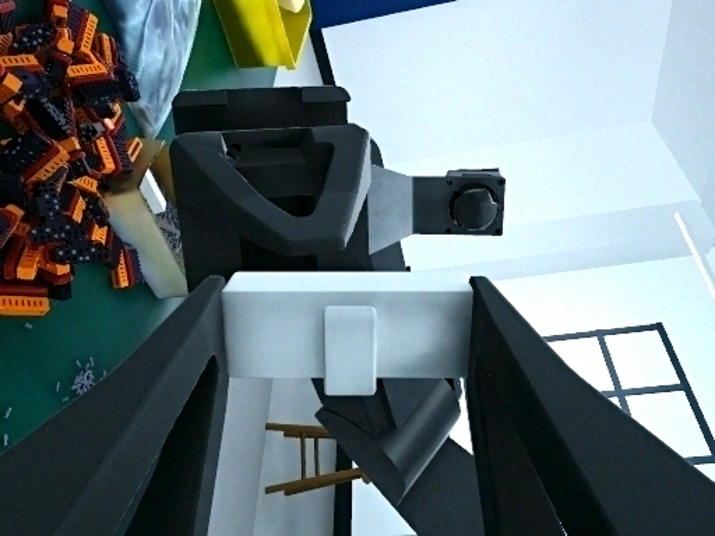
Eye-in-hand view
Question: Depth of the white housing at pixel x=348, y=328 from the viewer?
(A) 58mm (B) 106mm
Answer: (B) 106mm

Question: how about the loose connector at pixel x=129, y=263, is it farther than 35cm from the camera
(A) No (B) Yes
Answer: (B) Yes

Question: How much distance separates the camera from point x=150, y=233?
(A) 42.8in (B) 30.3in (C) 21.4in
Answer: (C) 21.4in

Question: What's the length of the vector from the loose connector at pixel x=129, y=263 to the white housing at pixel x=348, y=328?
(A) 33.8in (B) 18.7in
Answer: (B) 18.7in

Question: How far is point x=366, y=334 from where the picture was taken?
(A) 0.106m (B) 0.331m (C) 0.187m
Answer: (A) 0.106m

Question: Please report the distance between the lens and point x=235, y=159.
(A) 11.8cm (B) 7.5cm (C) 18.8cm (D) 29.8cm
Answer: (C) 18.8cm

